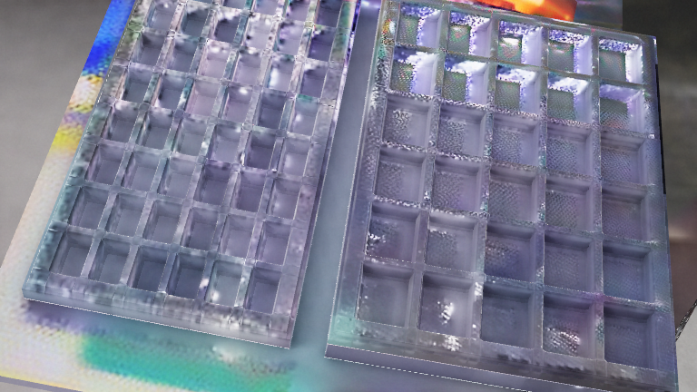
Q: What's the spatial distance between point (420, 1) and the compartment tray at pixel (514, 273) (inches)? Digits only.
A: 15.3
Q: Please report the distance between the lens and point (110, 159). Answer in inches. Digits only.
A: 43.6
Q: What is the distance between the camera and the compartment tray at pixel (514, 273) (inches)? Digits only.
A: 41.5
Q: From this vantage point, how far off is point (531, 42) (inches)? Digits only.
A: 49.1
Q: Can you tell how far point (181, 16) is from the camera (inches)? Digits only.
A: 47.9
Q: How far into the scene is point (443, 71), counting from the camera (inches)? Digits only.
A: 46.3
Q: Distance from point (181, 16) to point (110, 159) (inches)? Digits only.
A: 8.8
